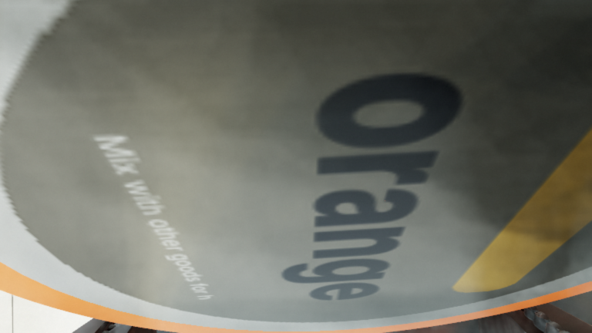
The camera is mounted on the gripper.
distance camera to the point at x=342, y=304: 7.1 cm
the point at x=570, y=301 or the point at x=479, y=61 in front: the point at x=479, y=61
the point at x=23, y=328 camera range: 134.8 cm
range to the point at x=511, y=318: 8.7 cm
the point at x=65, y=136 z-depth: 3.1 cm
